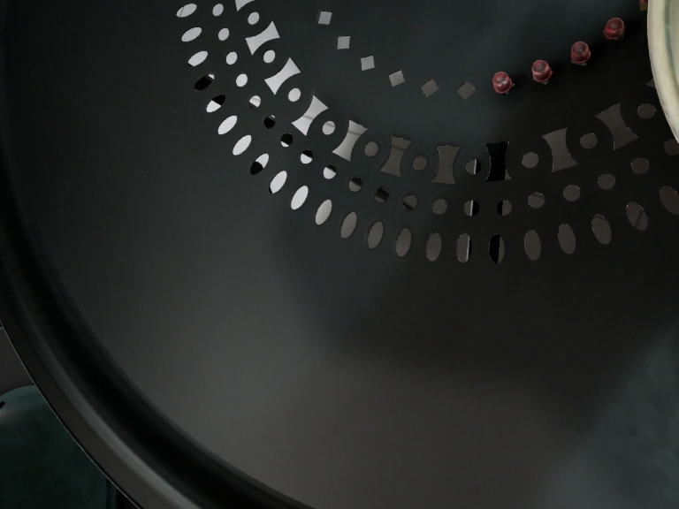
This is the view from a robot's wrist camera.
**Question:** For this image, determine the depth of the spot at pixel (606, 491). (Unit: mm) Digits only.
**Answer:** 222

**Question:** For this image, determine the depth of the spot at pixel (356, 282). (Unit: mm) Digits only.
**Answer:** 259

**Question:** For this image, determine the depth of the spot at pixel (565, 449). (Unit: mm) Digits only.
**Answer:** 227

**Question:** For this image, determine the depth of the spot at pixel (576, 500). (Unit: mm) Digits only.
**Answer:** 224

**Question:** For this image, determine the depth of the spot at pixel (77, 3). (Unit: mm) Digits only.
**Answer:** 323

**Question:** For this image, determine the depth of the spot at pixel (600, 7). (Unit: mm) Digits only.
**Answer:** 240

